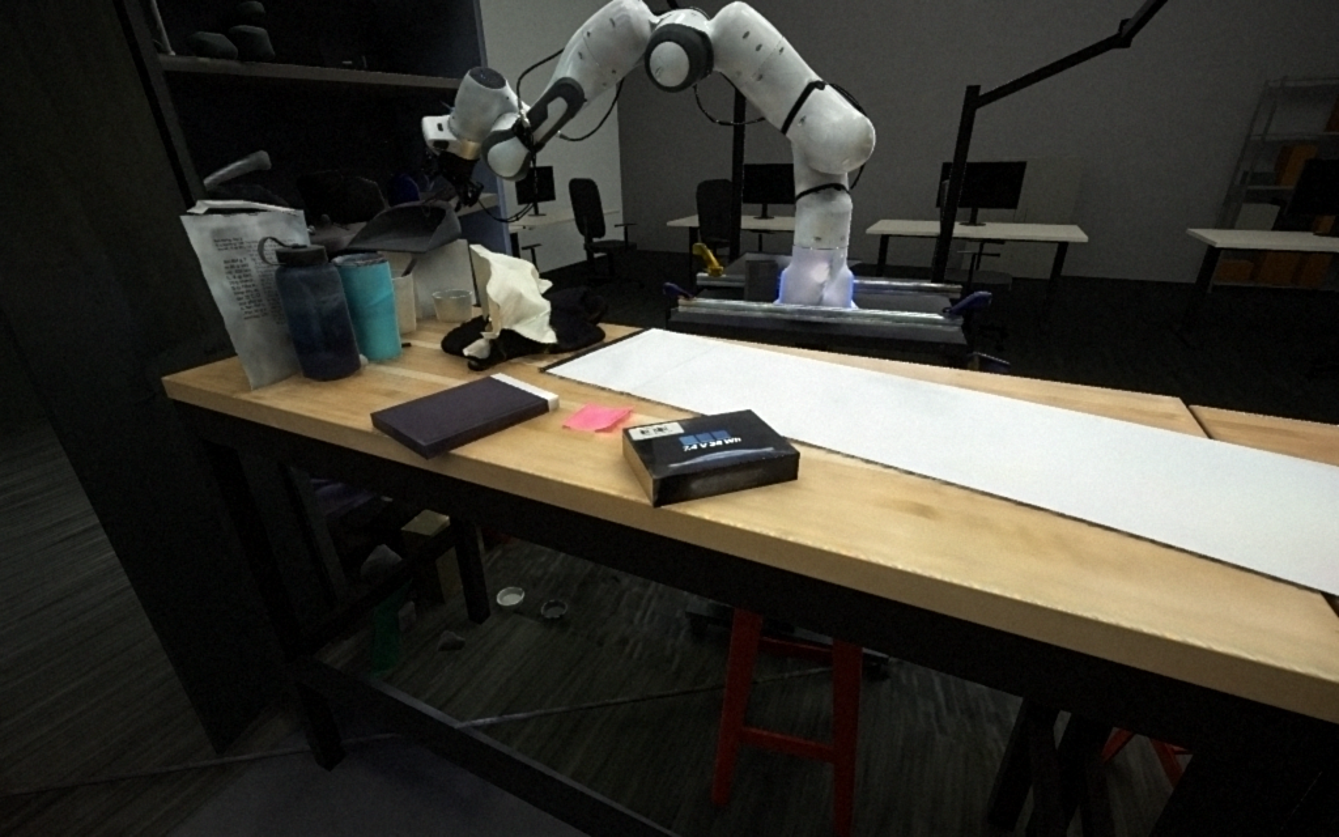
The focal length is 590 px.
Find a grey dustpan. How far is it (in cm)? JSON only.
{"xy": [423, 224], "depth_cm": 141.6}
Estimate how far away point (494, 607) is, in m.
1.931
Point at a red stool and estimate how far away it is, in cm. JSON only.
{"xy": [740, 675], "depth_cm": 118.6}
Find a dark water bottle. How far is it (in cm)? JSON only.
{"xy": [311, 290], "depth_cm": 91.6}
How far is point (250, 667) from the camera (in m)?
1.473
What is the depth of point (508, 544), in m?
2.231
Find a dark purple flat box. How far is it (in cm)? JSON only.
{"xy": [515, 404], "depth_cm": 83.5}
